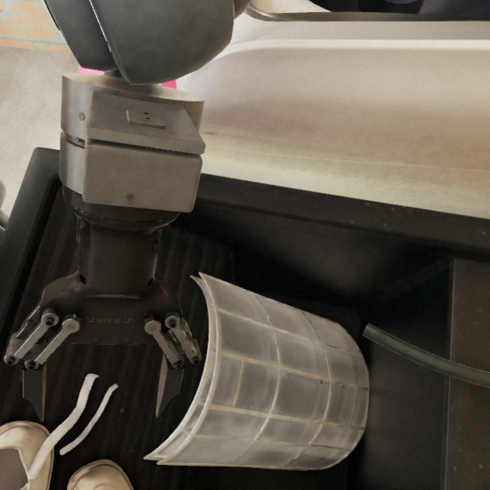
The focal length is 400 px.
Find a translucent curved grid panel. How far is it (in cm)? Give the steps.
Location: (292, 363)
Edge pixels: (256, 467), (291, 306)
Size in pixels = √((291 - 256)² + (467 - 306)²) = 165 px
Actual size ≈ 21.9 cm
Depth = focal length × actual size / size in pixels = 400 × 21.9 / 165 = 53.1 cm
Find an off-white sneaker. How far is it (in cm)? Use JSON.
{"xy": [20, 468], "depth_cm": 41.4}
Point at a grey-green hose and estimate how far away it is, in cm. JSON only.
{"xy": [450, 370], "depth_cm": 34.7}
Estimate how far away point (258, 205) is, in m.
0.438
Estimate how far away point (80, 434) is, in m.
0.437
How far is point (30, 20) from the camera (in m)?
1.506
